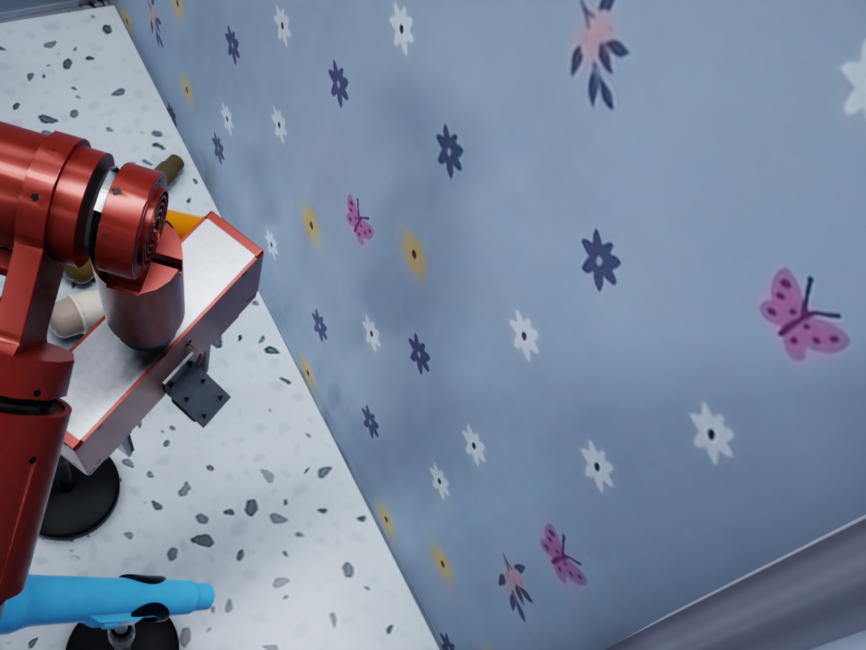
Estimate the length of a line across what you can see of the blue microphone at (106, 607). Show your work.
True span: about 3.9 cm
Opposite edges: (105, 576), (108, 628)
Apparent span = sqrt((108 - 105)^2 + (628 - 576)^2) = 52 px
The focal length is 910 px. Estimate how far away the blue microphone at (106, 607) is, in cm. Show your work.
Depth = focal length * true span / apparent span = 910 * 3.9 / 52 = 68.2 cm
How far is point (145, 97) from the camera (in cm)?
131.3
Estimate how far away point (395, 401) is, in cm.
94.7
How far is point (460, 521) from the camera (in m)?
0.903
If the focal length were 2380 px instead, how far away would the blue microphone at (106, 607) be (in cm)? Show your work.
Depth = focal length * true span / apparent span = 2380 * 3.9 / 52 = 178.5 cm
